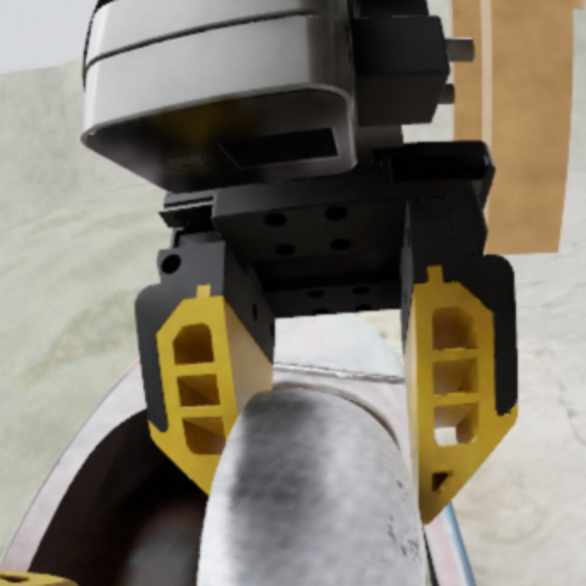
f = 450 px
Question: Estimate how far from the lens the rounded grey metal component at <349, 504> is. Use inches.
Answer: Somewhere near 2.9 inches.

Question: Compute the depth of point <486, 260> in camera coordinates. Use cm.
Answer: Somewhere near 10.1 centimeters.

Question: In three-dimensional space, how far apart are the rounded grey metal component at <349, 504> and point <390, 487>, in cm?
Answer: Roughly 1.3 centimeters in a straight line.

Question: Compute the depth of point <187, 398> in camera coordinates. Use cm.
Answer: Looks like 11.6 centimeters.

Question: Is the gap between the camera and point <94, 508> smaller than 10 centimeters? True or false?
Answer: False

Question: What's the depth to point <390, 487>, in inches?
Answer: 3.3 inches.

